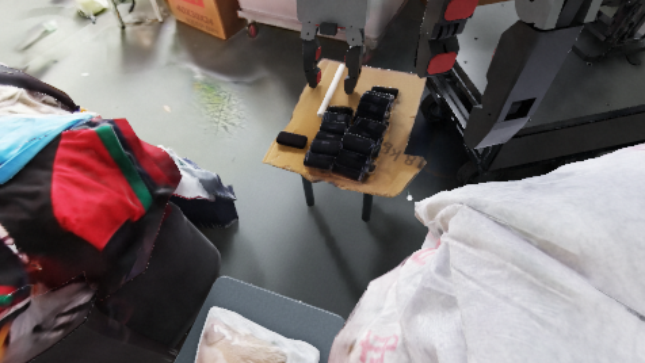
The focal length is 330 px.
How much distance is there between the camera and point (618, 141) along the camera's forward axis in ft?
2.92

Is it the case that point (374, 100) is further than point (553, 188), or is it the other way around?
point (374, 100)

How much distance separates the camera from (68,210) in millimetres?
521

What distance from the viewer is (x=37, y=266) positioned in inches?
19.81

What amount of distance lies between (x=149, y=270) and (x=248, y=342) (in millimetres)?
258

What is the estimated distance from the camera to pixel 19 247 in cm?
49.4

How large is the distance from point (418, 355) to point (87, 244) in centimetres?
52.3

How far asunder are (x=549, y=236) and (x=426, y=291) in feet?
0.41

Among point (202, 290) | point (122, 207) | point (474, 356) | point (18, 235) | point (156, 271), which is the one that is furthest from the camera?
point (202, 290)

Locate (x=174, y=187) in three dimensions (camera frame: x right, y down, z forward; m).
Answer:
(-0.317, 0.011, 0.692)

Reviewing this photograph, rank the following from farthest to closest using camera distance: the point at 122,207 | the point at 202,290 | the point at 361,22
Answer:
1. the point at 202,290
2. the point at 361,22
3. the point at 122,207

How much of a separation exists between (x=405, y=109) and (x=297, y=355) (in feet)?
2.12

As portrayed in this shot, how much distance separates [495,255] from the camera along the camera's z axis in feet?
0.95

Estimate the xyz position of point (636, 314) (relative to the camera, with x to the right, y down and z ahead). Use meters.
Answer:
(0.227, 0.096, 0.249)

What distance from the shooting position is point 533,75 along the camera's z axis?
0.896 feet

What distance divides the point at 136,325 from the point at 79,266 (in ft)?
0.73

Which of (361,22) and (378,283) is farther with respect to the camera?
(361,22)

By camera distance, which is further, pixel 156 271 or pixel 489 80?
pixel 156 271

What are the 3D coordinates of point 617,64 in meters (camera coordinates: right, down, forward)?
(0.761, -0.306, 0.854)

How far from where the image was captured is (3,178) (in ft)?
1.70

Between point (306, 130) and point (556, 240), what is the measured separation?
669 millimetres

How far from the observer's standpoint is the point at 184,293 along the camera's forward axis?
0.83m

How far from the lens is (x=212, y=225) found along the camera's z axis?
1.08 metres
